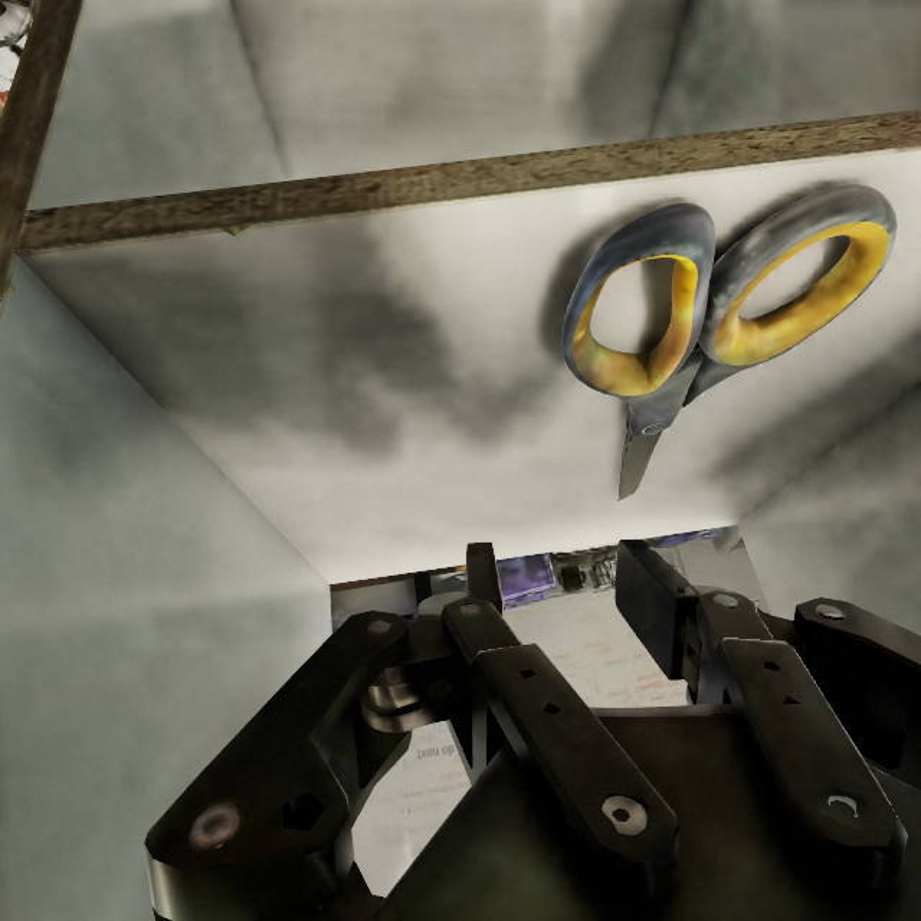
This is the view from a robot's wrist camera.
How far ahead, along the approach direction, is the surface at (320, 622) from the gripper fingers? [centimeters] Approximately 15.7 cm.
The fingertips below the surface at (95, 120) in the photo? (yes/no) Yes.
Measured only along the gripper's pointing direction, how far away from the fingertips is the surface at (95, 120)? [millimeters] Approximately 30 mm.
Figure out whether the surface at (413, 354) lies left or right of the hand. Left.
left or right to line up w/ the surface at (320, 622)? Left.
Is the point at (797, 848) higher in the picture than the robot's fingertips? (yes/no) No.
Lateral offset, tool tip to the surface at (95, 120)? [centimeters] Left: 13.0 cm.
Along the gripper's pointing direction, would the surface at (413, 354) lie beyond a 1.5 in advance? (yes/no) No.
